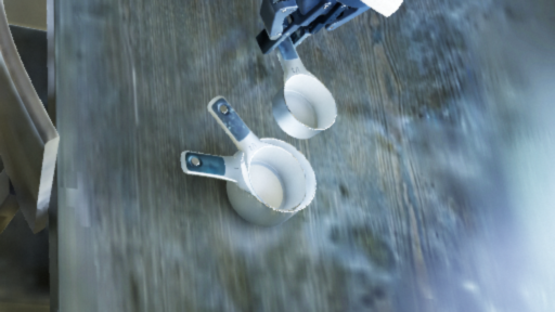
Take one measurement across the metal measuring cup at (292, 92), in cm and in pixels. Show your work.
Physical size ≈ 5.7 cm
Endpoints: (272, 108), (315, 76)
Apparent size = sqrt((315 - 272)^2 + (108 - 76)^2) = 54 px
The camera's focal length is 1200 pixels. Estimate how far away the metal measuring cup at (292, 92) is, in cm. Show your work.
Depth = focal length * physical size / apparent size = 1200 * 5.7 / 54 = 126.7 cm
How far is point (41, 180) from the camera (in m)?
1.103
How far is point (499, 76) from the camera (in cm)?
153.9
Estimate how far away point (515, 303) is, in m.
1.357
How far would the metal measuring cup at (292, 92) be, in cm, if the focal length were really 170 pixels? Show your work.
Depth = focal length * physical size / apparent size = 170 * 5.7 / 54 = 17.9 cm
